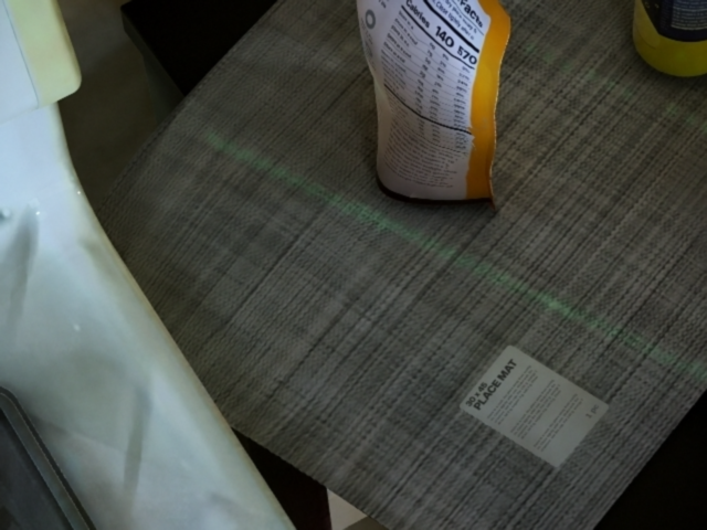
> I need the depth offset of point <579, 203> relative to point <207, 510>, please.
0.28 m
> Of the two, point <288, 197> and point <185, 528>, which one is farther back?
point <288, 197>
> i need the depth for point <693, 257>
1.40 m
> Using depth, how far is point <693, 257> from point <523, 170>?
0.10 m
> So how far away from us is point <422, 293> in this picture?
1.39 m
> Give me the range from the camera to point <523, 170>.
1.43 m
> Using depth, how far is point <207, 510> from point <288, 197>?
0.32 m
